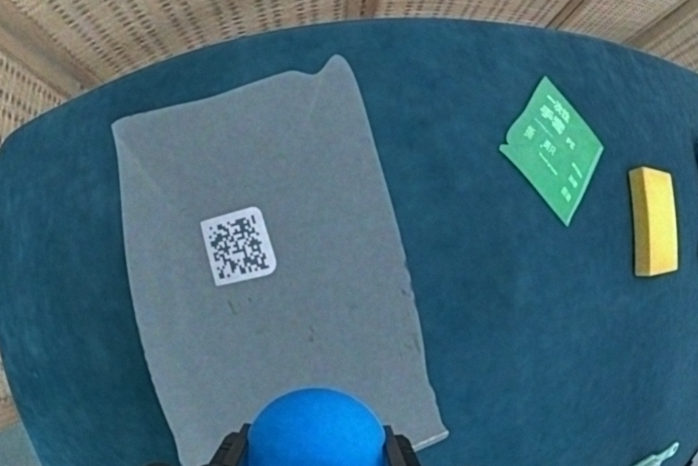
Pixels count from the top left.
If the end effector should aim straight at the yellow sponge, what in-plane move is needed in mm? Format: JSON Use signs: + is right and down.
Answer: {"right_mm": 314, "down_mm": -121}
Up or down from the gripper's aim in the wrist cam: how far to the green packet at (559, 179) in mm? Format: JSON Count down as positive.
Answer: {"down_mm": -142}
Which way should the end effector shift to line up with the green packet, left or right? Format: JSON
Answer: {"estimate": "right"}
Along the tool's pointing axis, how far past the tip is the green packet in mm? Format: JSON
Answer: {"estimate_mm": 64}
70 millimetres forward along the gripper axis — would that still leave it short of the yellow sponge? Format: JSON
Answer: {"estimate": false}
